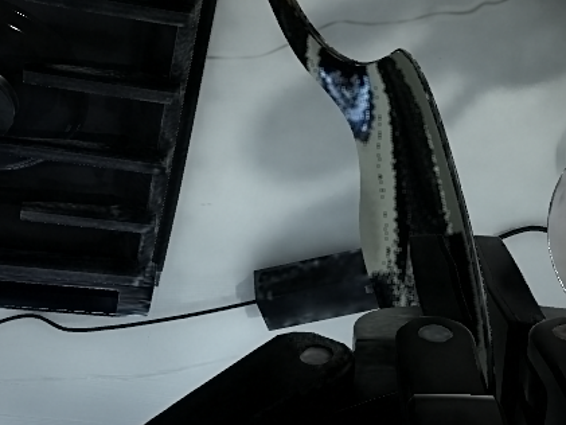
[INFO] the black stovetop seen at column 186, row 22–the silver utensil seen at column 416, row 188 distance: 12 in
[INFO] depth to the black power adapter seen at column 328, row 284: 26 in
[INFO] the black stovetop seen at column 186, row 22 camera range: 18 in
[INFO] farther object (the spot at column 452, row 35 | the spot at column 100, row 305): the spot at column 100, row 305
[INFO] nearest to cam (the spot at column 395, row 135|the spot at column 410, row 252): the spot at column 410, row 252
